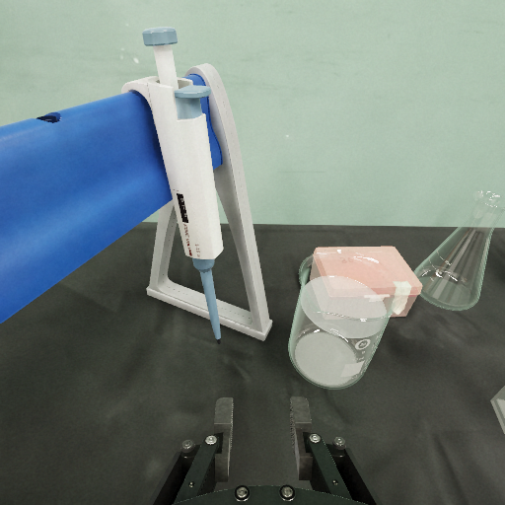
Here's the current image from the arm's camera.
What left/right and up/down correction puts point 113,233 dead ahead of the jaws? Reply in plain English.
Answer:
Go 8.0 cm to the left and 8.6 cm up.
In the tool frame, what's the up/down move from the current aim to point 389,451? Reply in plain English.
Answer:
Shift 12.5 cm down to line up.
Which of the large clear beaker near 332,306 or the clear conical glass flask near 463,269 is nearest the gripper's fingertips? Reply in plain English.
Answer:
closer: the large clear beaker
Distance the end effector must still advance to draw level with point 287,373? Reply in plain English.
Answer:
That'd be 17.1 cm.
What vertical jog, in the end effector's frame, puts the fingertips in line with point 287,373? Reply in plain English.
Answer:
In the gripper's frame, the vertical correction needed to align with point 287,373 is 9.0 cm down.
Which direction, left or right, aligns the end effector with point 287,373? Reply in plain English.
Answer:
Right, no doubt.
